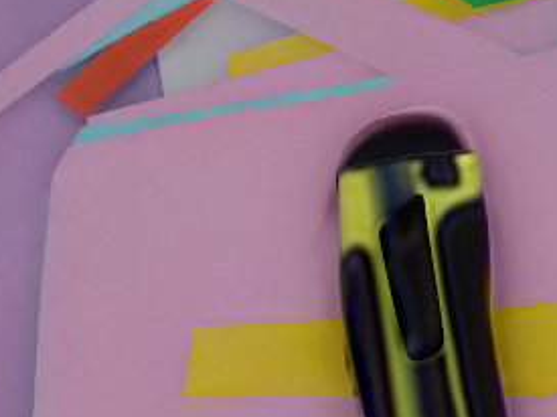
I'm trying to figure out how much farther back the orange scrap at <118, 67> is than the spot at <173, 391>. Any idea?
(A) 3.4 centimeters (B) 6.9 centimeters (C) 4.8 centimeters (D) 2.3 centimeters
B
How far from the camera would you say the spot at <181, 304> is?
(A) 21.4 centimeters (B) 36.7 centimeters
B
How much distance lies between the spot at <181, 304> and the orange scrap at <118, 67>, point to point?
(A) 23.9 centimeters (B) 37.1 centimeters (C) 15.4 centimeters (D) 9.9 centimeters
D
How far back from the lens is the spot at <7, 393>?
(A) 38.5 centimeters (B) 82.7 centimeters
A
